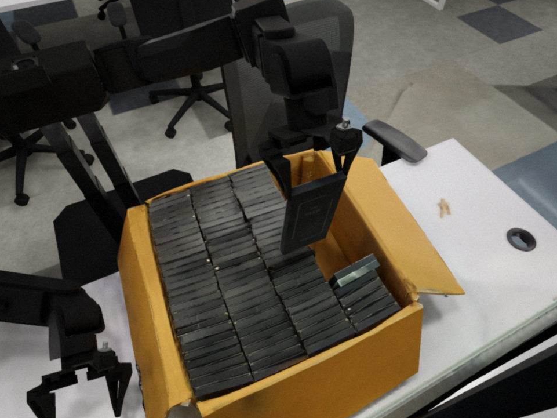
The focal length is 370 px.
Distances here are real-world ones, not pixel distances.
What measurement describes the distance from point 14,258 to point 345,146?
74.92 inches

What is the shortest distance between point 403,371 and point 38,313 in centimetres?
69.2

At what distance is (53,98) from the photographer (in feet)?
2.67

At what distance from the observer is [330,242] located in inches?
37.28

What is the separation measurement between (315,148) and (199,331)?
0.87 m

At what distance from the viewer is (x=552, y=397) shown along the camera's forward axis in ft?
0.81

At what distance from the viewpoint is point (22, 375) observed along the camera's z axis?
2.585ft

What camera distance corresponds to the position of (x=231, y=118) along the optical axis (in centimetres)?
100.8

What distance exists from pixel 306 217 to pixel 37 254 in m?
1.69

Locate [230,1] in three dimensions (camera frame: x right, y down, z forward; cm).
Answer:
(-22.6, -99.1, 175.4)

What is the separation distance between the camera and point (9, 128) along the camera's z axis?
82.0 centimetres

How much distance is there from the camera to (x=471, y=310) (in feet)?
2.82

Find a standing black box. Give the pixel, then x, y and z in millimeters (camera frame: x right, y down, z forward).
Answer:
[347,301], at (125, 167, 663)

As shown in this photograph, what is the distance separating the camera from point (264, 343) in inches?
24.60

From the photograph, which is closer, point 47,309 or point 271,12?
point 271,12

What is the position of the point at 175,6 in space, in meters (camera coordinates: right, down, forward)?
(-0.466, -0.915, 1.665)

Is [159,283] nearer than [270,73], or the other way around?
[270,73]

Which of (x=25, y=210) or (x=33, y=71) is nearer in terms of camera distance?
(x=33, y=71)
